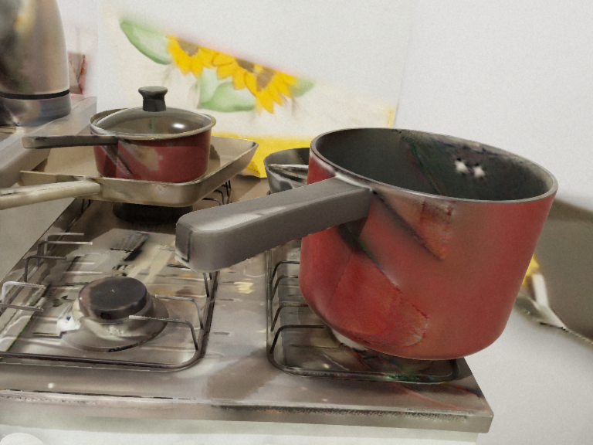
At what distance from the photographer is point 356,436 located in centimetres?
45.8

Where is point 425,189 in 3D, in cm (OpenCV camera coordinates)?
(14.2, -3.6, 58.0)

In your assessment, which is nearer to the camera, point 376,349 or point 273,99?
point 376,349

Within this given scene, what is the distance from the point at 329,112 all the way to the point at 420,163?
1.158ft

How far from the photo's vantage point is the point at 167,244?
68.8 centimetres

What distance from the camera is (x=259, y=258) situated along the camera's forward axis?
0.654m

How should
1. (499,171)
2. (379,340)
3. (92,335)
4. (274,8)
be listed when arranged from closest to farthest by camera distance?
(379,340), (92,335), (499,171), (274,8)

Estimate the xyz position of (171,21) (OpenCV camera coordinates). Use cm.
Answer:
(-19.9, -32.1, 83.6)

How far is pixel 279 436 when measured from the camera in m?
0.455

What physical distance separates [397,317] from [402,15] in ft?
1.984

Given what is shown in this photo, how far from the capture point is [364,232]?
0.405 metres

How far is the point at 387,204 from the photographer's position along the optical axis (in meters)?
0.386

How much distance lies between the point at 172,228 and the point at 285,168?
18.8 cm

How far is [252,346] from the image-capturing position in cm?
49.1

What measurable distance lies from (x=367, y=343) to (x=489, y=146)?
0.242 m

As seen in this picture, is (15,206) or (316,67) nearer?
(15,206)

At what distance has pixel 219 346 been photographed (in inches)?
19.16
